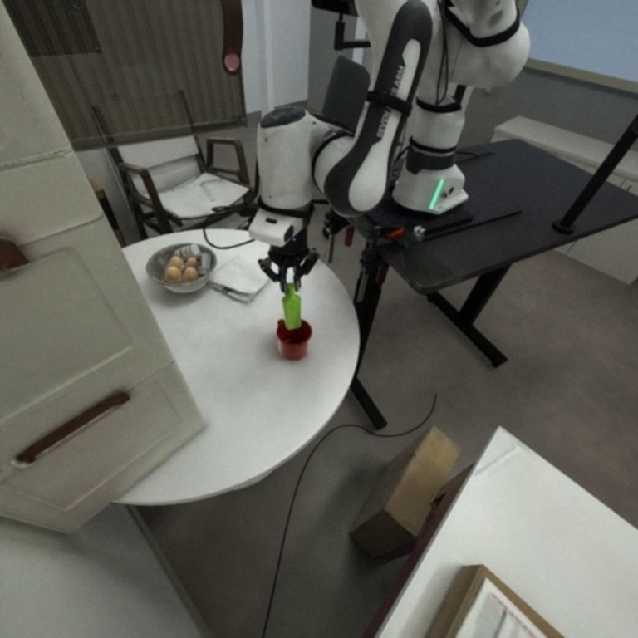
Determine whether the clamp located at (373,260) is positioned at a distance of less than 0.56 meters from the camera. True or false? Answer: false
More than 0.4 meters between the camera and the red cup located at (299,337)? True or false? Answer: true
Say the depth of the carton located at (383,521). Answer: Looks like 0.935 meters.
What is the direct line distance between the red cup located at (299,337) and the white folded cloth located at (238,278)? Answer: Looks like 0.290 meters.
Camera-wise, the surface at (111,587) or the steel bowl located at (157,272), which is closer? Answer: That would be the surface at (111,587).
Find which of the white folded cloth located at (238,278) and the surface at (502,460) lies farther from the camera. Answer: The farther one is the white folded cloth located at (238,278).
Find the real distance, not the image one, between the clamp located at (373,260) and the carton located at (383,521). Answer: About 0.745 meters.
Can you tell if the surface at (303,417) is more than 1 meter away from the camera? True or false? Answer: false
